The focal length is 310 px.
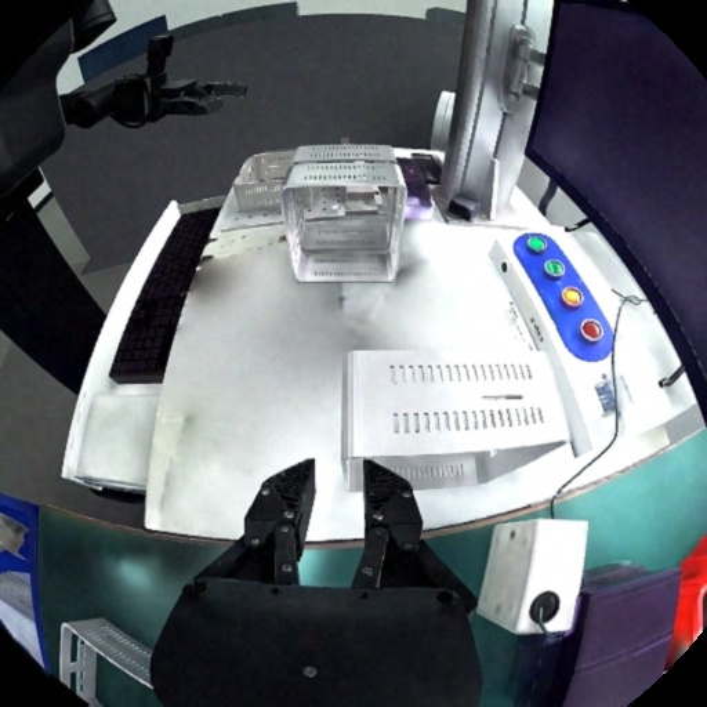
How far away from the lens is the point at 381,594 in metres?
0.07

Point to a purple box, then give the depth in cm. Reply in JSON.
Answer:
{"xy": [590, 609], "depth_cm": 10.9}

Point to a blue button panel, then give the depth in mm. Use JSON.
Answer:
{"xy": [555, 275], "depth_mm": 321}

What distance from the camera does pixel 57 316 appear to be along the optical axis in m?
0.38

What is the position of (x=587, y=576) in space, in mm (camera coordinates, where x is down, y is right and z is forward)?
(204, 214, 169)

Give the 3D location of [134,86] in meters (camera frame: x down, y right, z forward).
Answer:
(-0.479, -0.392, 0.298)

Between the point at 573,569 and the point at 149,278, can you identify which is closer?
the point at 573,569

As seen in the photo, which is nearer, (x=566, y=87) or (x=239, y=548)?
(x=239, y=548)

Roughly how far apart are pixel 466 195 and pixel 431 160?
0.24 meters

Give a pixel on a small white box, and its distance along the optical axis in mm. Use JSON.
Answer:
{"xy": [548, 559], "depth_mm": 146}

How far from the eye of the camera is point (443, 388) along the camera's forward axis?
150mm

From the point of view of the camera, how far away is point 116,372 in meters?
0.37

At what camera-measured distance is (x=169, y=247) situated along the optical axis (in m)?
0.53

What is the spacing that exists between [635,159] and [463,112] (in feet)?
0.93

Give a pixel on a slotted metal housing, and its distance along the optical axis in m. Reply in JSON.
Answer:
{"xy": [420, 449], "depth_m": 0.133}

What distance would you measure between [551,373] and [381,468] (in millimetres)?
116

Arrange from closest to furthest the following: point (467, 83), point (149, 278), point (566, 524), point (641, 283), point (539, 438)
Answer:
point (539, 438) < point (566, 524) < point (641, 283) < point (467, 83) < point (149, 278)

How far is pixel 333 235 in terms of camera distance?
17.13 inches

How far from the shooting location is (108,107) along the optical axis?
31.7 centimetres

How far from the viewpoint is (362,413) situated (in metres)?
0.14

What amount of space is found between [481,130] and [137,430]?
65.7 centimetres
